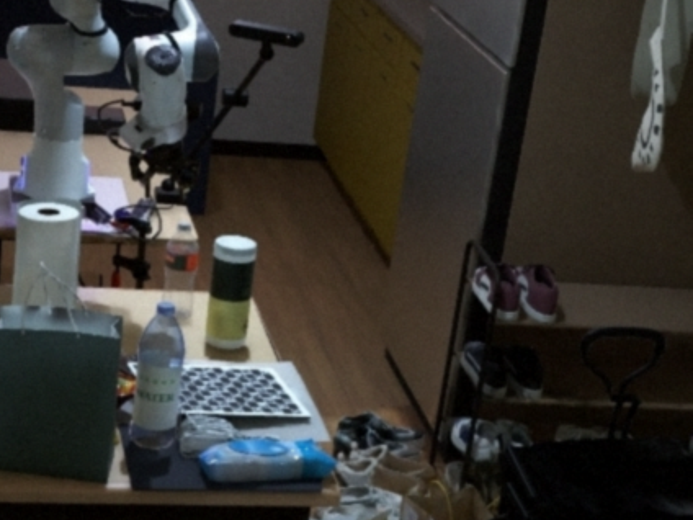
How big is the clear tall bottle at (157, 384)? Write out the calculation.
Actual size ≈ 24.3 cm
Edge pixels: (150, 449), (165, 315)
Size in the image = √((165 - 150)² + (449 - 315)²) = 135 px
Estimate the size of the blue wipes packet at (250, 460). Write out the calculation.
Actual size ≈ 22.7 cm
Edge pixels: (201, 462), (329, 457)
Size in the image = √((329 - 201)² + (462 - 457)²) = 128 px
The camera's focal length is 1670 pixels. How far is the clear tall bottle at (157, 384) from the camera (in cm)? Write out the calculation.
Depth = focal length · actual size / size in the image = 1670 · 24.3 / 135 = 300.6 cm
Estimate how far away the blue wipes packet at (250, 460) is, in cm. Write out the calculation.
Depth = focal length · actual size / size in the image = 1670 · 22.7 / 128 = 296.2 cm
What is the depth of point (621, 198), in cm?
444.9
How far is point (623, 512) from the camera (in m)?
3.03
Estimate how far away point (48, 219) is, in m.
3.12
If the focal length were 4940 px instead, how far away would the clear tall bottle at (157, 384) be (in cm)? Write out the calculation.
Depth = focal length · actual size / size in the image = 4940 · 24.3 / 135 = 889.2 cm
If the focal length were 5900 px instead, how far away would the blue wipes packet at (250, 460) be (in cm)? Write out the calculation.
Depth = focal length · actual size / size in the image = 5900 · 22.7 / 128 = 1046.3 cm
